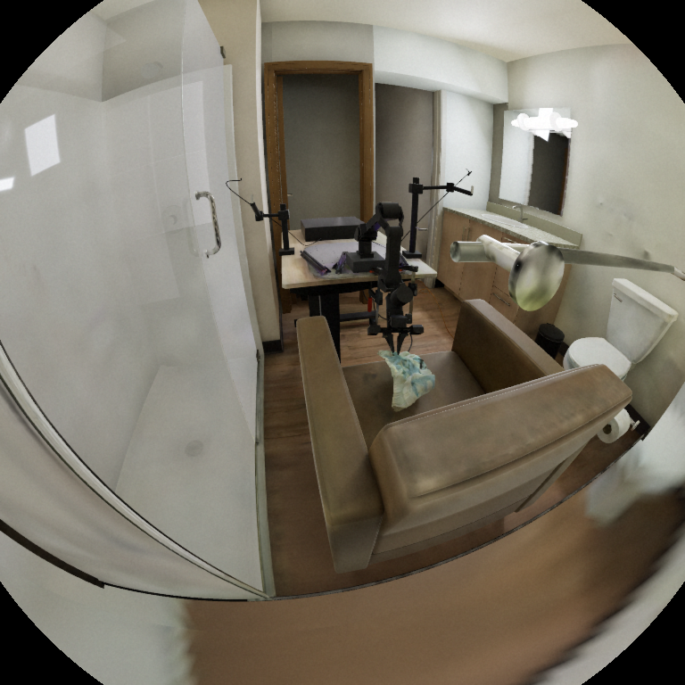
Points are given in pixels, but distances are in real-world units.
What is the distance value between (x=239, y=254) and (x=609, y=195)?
8.115ft

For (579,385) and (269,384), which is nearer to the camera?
(579,385)

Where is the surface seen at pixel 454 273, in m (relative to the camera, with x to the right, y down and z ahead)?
(1.055, -0.651, 2.520)

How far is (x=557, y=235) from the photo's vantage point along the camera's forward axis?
1720mm

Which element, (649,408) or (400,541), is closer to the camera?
(400,541)

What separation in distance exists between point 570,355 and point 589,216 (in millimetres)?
1157

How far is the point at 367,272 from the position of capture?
1185 millimetres

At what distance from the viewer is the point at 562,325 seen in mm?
1857

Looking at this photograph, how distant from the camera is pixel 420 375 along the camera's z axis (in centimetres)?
87.2

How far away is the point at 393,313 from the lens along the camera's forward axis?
93.9 centimetres

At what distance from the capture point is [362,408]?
3.054 feet

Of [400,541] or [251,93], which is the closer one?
[400,541]

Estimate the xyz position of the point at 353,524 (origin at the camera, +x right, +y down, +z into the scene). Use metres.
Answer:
(0.019, 0.318, 0.433)

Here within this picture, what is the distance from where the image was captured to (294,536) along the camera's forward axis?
0.956 meters

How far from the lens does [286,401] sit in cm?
160.2

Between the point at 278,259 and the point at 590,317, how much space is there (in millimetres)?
2472

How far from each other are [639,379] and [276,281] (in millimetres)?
2855
